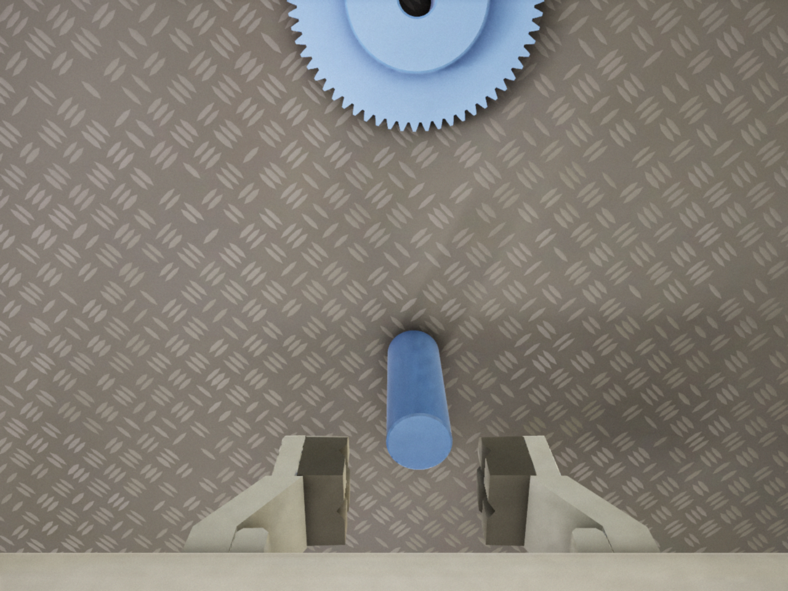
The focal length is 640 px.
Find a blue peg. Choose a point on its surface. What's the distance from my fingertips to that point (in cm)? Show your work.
Where the fingertips would meet: pixel (413, 458), depth ≈ 15.1 cm
Blue peg: pixel (414, 361), depth ≈ 17.8 cm
Ahead = object depth − fingertip depth = 17.8 − 15.1 = 2.7 cm
Right of the fingertips ≈ 0.1 cm
Down from the fingertips ≈ -2.0 cm
Distance = √(ahead² + right² + down²) = √(2.7² + 0.1² + (-2.0)²) = 3.4 cm
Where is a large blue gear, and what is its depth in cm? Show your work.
Location: (481, 42)
Edges: (307, 65), (522, 65)
Apparent size = 522 − 307 = 215 px
Actual size ≈ 5.4 cm
Distance = focal length × actual size ÷ apparent size = 640 × 5.4 ÷ 215 = 16.1 cm
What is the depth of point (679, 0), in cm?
16.7
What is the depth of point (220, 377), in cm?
20.5
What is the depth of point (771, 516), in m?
0.225
